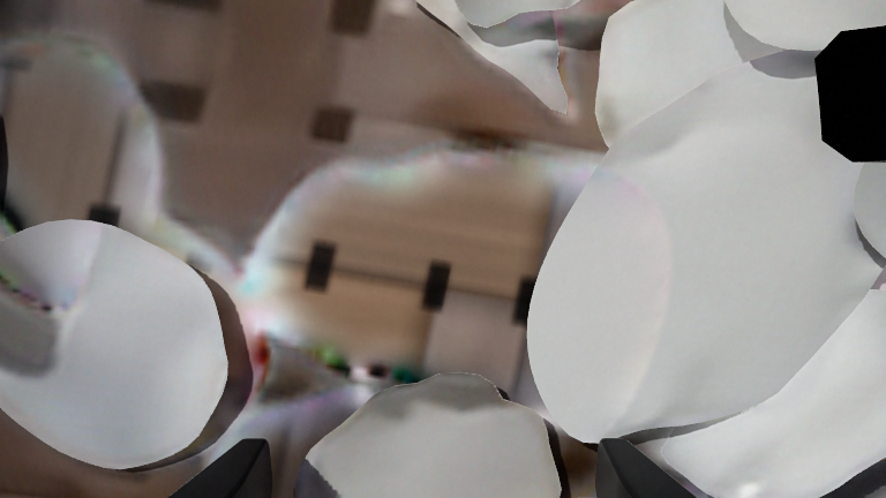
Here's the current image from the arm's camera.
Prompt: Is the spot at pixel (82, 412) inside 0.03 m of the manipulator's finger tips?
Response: No.

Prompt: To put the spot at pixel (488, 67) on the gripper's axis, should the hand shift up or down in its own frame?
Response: Up.

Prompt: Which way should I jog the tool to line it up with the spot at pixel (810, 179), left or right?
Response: Right.

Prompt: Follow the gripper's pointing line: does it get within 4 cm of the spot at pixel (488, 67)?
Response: No.

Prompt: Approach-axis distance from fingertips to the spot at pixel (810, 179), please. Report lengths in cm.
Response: About 1.9 cm.

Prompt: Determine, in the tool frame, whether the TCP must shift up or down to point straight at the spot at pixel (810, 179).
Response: Up.

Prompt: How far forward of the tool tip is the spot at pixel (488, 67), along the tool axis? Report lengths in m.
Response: About 0.029 m.

